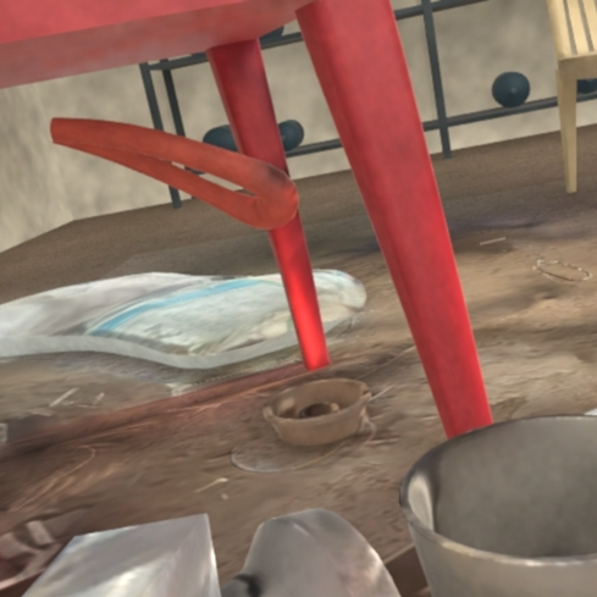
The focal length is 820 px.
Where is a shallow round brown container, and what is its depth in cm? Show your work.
Pixel: (327, 418)
Opposite edges: (272, 424), (369, 399)
Size in the image = √((369 − 272)² + (424 − 399)²) = 100 px
True size ≈ 13.5 cm
Distance from the camera = focal length × true size ÷ size in the image = 820 × 13.5 ÷ 100 = 110.7 cm
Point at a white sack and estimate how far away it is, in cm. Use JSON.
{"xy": [145, 307], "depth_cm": 174.7}
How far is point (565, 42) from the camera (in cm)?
238.3
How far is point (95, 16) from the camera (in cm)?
73.3
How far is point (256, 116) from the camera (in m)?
1.268
